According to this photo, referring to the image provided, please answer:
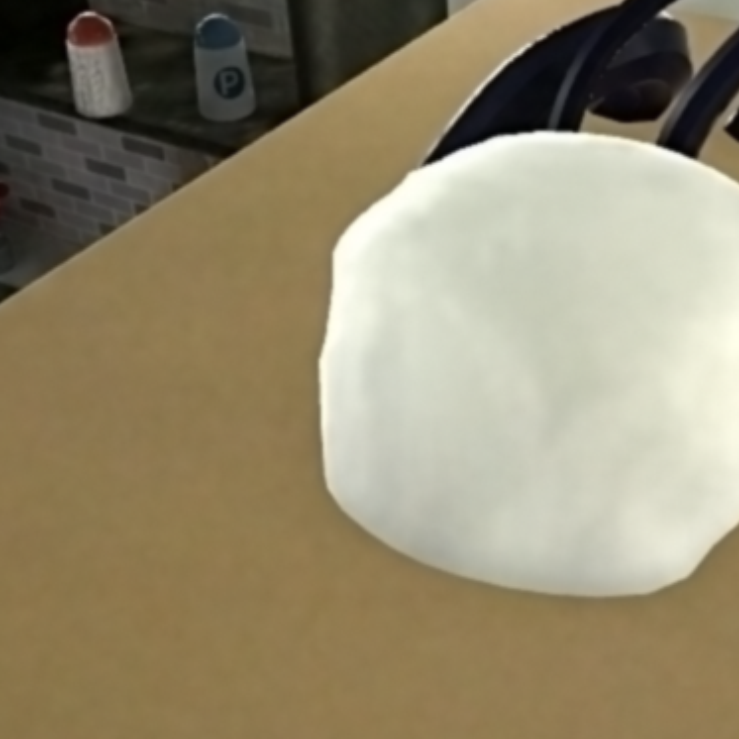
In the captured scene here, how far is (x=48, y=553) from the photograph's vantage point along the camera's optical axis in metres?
0.18

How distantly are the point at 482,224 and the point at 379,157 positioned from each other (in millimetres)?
90

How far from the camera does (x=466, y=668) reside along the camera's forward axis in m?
0.16

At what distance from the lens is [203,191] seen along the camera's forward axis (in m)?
0.26

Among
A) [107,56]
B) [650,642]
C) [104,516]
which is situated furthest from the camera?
[107,56]

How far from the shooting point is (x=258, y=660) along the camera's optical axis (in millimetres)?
163

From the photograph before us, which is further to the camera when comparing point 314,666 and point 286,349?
point 286,349

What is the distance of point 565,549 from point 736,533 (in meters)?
0.02

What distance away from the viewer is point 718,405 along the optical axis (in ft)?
0.53

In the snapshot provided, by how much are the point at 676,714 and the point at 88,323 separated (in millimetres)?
111

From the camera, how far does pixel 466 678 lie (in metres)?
0.16

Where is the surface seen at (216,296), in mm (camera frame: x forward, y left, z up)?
(227, 23, 11)

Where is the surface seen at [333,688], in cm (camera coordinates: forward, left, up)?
(15.8, 0.4, -3.4)

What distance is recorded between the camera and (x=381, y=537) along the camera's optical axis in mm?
177

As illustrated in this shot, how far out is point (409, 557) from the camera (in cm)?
17.4

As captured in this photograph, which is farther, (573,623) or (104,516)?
(104,516)
